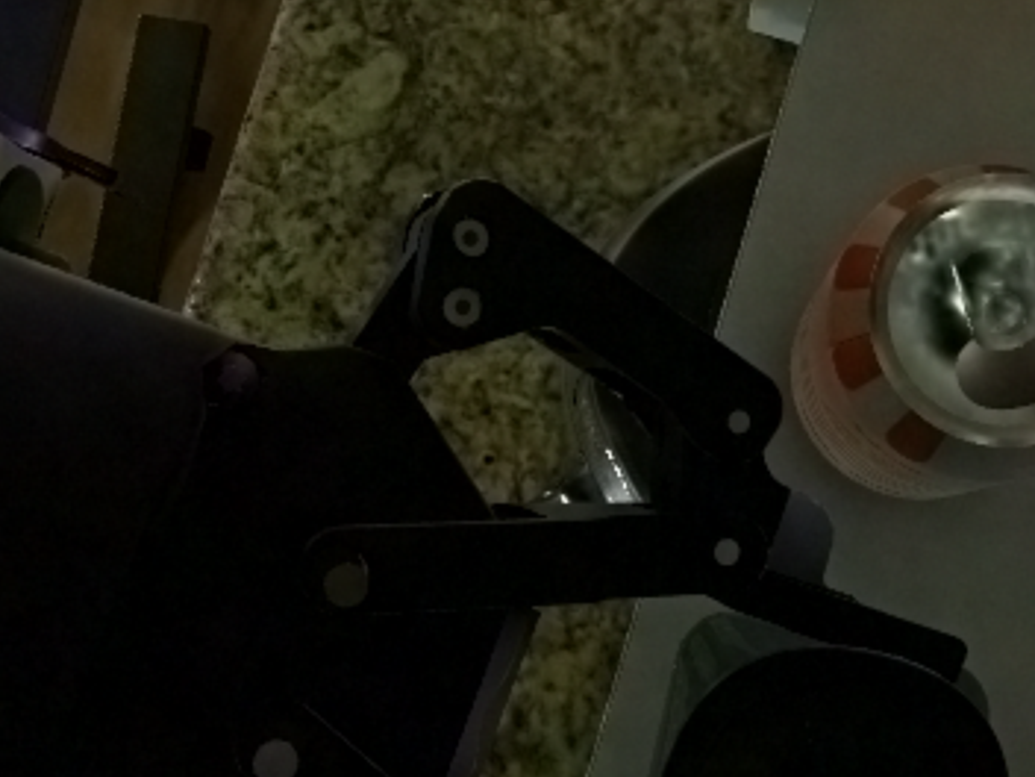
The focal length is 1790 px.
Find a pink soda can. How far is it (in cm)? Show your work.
Pixel: (957, 360)
Opposite edges: (926, 173), (1004, 482)
Apparent size = √((1004 - 926)² + (482 - 173)²) = 319 px
Real size ≈ 6.5 cm
Depth = focal length × real size / apparent size = 1790 × 6.5 / 319 = 36.5 cm
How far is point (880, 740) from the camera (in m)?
0.260
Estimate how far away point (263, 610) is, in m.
0.244
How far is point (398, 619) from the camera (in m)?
0.249
